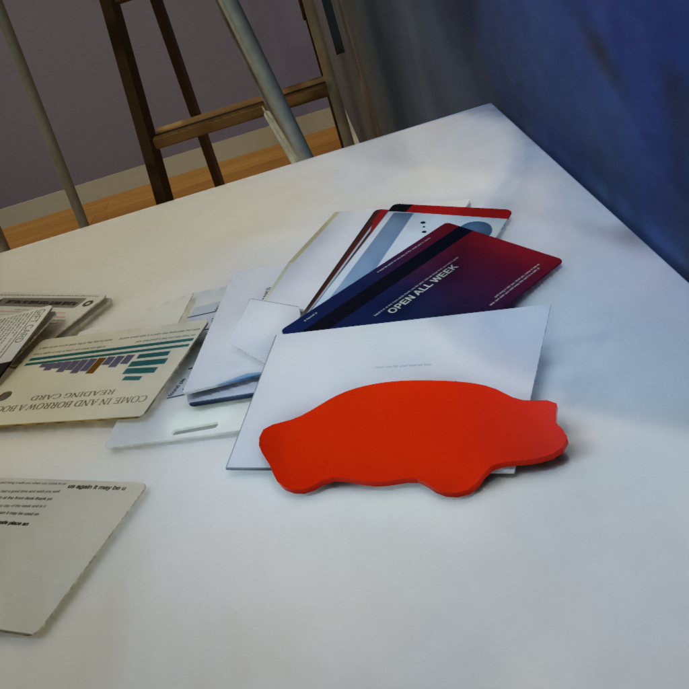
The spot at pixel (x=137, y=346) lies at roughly 31.0 cm from the camera.
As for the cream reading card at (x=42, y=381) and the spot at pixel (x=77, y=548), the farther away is the cream reading card at (x=42, y=381).
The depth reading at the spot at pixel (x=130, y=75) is 147.5 cm.
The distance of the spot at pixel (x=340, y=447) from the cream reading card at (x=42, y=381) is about 15.0 cm.
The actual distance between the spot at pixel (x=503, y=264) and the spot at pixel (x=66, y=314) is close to 20.3 cm.
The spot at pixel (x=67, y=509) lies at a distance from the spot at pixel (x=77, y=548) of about 2.1 cm.
